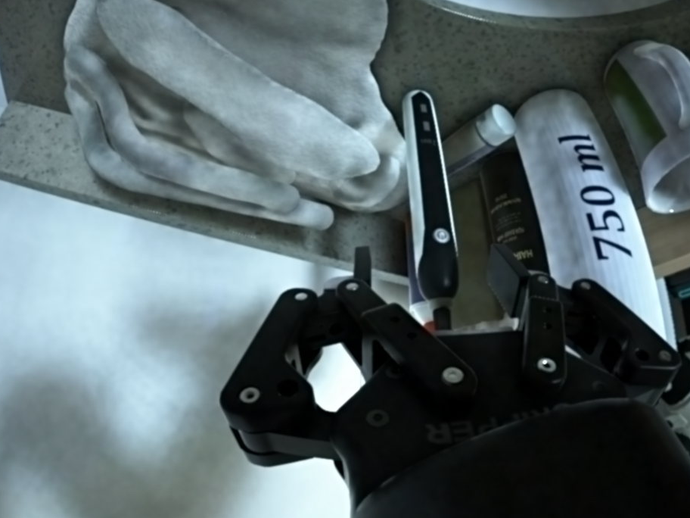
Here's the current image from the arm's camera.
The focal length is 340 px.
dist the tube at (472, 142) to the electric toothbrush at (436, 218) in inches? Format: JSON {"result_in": 4.0}
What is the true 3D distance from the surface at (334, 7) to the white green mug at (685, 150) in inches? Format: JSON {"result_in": 8.6}
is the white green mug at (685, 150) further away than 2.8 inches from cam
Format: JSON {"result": true}
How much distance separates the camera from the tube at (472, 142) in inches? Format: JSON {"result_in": 9.7}
